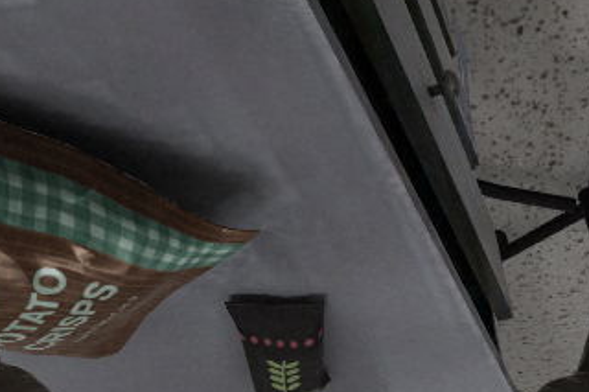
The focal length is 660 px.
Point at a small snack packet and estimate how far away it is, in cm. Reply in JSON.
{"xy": [280, 354], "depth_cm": 46.5}
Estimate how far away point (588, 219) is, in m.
1.439
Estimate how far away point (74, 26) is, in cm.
27.2
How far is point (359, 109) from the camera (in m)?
0.306
